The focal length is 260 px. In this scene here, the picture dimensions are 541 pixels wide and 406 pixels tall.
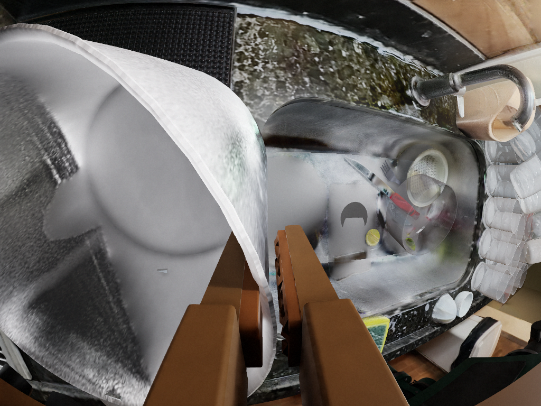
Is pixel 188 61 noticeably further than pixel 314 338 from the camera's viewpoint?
Yes

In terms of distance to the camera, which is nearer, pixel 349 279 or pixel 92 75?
pixel 92 75

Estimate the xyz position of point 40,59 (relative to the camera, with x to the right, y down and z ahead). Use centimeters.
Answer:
(-7.4, -4.6, 4.9)

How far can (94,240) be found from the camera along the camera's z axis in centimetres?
15.4

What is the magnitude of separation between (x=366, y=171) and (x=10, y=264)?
590mm

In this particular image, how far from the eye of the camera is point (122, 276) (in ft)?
0.502

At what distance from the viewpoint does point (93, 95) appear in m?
0.122

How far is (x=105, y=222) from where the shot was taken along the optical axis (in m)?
0.173

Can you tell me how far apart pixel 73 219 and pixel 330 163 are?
47.3 cm

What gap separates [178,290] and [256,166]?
113mm

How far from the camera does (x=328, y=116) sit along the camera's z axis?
0.381 m

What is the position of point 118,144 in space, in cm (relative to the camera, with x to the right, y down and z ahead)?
(-10.7, -4.1, 15.4)

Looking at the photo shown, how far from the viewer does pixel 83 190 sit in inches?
6.15

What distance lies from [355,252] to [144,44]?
1.856ft

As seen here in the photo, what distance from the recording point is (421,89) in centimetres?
33.7

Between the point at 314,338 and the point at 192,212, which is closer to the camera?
the point at 314,338

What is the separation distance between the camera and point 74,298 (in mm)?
114
